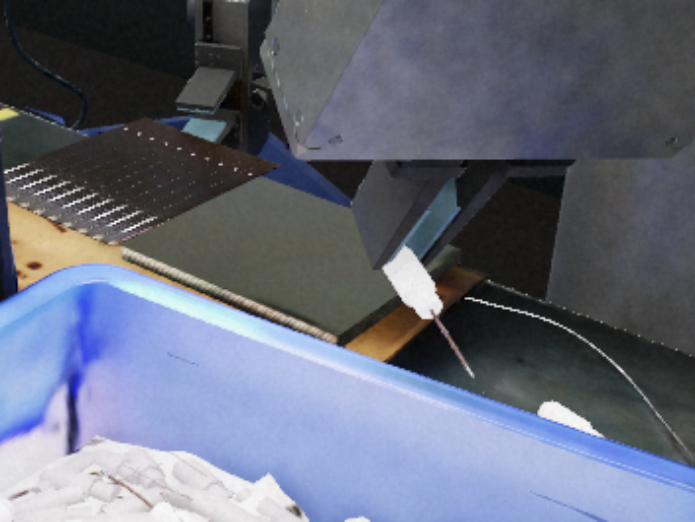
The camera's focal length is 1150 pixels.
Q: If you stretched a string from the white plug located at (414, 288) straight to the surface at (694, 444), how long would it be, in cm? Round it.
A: Best guess: 22 centimetres.
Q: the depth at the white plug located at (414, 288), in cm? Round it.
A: Depth: 42 centimetres.
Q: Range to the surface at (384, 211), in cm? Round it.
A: 42 centimetres or so.
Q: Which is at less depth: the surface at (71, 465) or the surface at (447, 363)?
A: The surface at (71, 465) is nearer the lens.
